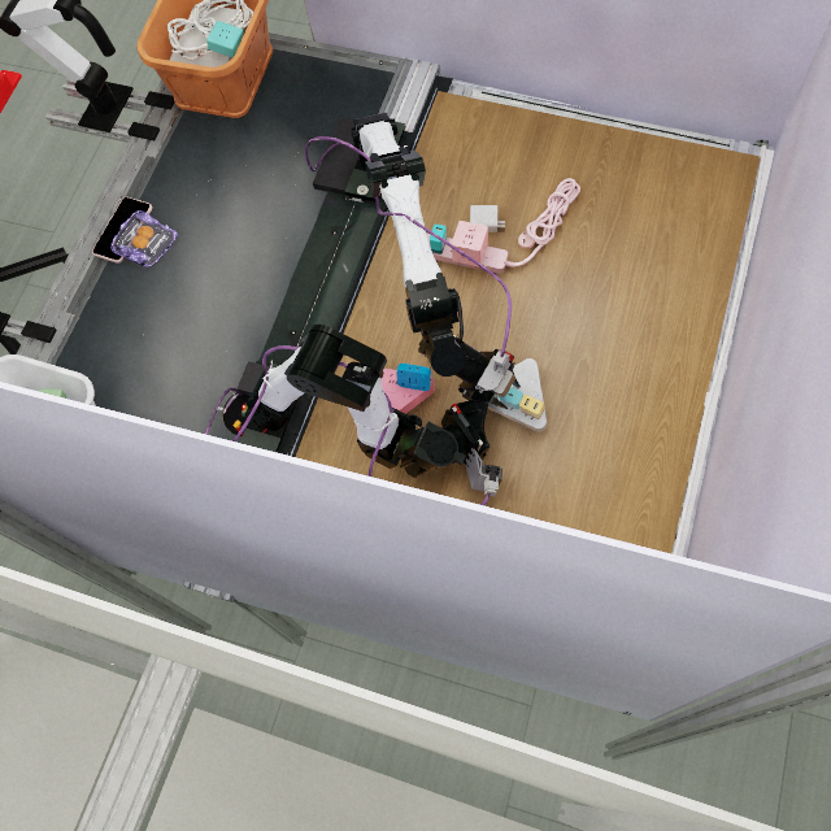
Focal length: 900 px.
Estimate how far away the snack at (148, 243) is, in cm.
197.3
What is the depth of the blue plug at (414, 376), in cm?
172.1
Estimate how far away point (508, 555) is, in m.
0.771
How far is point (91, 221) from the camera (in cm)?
193.9
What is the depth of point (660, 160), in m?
1.890
